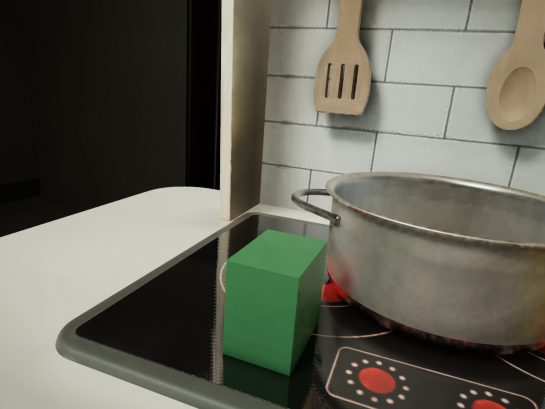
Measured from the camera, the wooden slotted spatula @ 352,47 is 275 millimetres away.
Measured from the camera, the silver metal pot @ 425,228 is 136 millimetres away.
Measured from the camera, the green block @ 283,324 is 130 millimetres away.
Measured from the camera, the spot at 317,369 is 139 millimetres away.
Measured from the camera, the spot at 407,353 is 152 millimetres away.
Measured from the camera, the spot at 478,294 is 139 millimetres away.
